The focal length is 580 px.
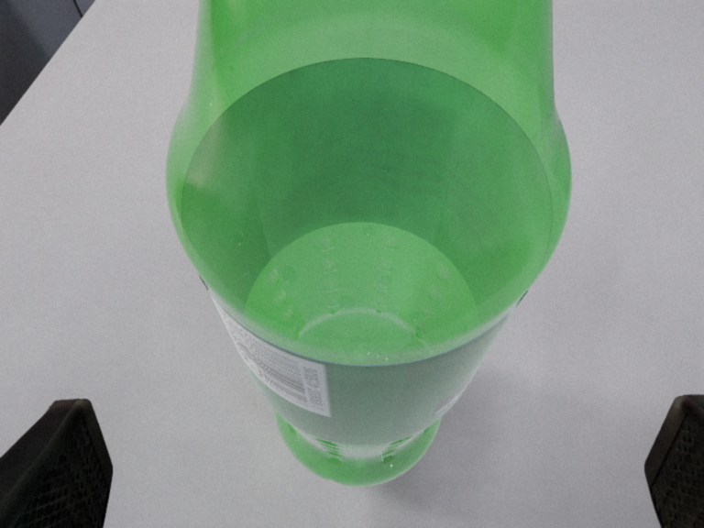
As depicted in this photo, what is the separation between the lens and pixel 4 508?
77 millimetres

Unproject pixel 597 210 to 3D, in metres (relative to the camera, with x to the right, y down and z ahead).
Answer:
(0.120, -0.026, 0.284)

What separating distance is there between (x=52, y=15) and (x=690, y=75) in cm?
61.0

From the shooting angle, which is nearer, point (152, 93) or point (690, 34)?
point (152, 93)

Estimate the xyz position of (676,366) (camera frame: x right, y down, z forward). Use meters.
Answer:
(0.138, 0.044, 0.247)

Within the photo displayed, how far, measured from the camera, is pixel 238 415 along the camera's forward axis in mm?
237

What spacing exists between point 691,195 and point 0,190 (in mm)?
343

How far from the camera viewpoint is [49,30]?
2.113 feet

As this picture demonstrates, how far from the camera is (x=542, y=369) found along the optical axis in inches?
9.69

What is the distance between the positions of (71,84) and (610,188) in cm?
29.2

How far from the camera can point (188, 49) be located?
33.3cm

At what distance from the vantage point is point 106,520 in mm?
218

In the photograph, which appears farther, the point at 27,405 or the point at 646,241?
the point at 646,241

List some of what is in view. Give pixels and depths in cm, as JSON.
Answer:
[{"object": "green bottle", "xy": [306, 138], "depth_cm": 5.7}]

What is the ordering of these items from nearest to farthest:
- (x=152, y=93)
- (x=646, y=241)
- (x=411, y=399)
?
(x=411, y=399)
(x=646, y=241)
(x=152, y=93)

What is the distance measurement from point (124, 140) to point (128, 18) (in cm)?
9.3

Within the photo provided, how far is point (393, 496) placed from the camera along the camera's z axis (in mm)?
223

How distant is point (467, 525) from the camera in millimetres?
218
